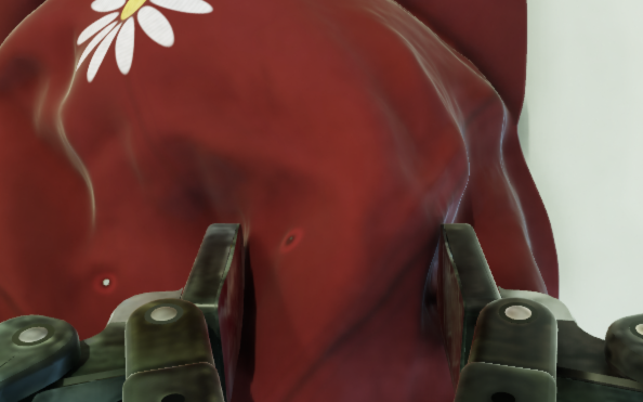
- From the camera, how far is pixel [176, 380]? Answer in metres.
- About 0.096 m.
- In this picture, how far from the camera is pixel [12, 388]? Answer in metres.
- Somewhere near 0.108 m.
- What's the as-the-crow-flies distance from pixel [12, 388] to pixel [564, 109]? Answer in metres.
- Roughly 0.200 m.
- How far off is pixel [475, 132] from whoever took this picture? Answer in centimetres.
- Around 20.3 cm.
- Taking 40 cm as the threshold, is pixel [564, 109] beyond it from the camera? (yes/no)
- no
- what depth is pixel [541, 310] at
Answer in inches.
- I'd say 4.7 in.
